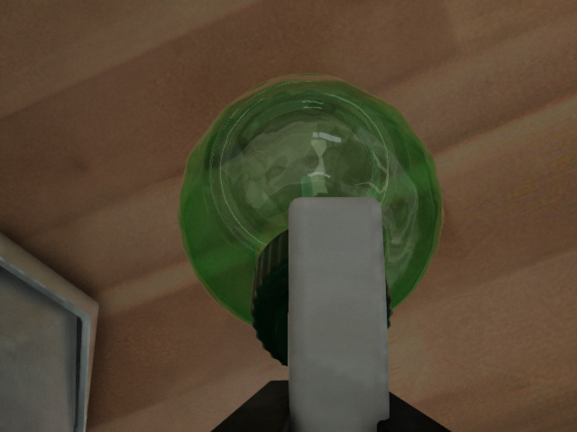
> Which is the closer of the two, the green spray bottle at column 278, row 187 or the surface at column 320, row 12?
The green spray bottle at column 278, row 187.
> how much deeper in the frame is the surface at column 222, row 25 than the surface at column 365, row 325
157 mm.
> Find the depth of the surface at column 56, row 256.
280 mm.
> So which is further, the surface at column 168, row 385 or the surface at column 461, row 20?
The surface at column 168, row 385.
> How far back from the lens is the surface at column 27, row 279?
260 mm.
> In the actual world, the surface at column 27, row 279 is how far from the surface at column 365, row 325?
202 mm.
